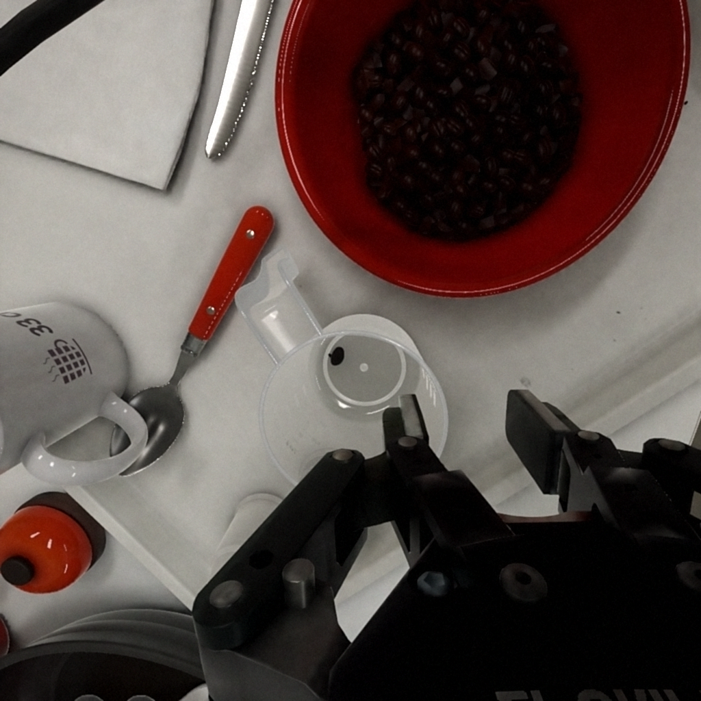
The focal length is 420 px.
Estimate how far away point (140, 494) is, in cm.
30.1
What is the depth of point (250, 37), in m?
0.218
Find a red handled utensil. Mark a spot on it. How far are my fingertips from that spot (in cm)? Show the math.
Where the fingertips would meet: at (460, 415), depth ≈ 16.5 cm
Red handled utensil: at (155, 408), depth ≈ 28.1 cm
Ahead = object depth − fingertip depth = 28.1 − 16.5 = 11.6 cm
Right of the fingertips ≈ -17.4 cm
Down from the fingertips ≈ 1.3 cm
Straight-line distance = √(ahead² + right² + down²) = √(11.6² + (-17.4)² + 1.3²) = 21.0 cm
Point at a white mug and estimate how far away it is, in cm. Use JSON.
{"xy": [58, 366], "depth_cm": 22.1}
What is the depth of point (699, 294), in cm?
23.2
